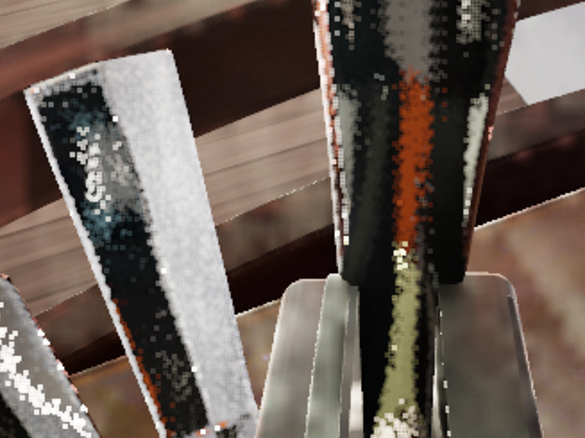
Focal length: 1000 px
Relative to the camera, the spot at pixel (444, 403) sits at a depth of 2.8 inches.
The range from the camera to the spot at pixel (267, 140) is 55.2 inches.
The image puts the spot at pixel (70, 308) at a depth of 13.5 inches.
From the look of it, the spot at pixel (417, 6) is 2.6 inches from the camera.
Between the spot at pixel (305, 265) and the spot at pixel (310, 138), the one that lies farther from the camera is the spot at pixel (310, 138).
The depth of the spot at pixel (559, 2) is 13.6 inches.
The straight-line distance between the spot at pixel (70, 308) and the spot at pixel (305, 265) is 3.2 inches.
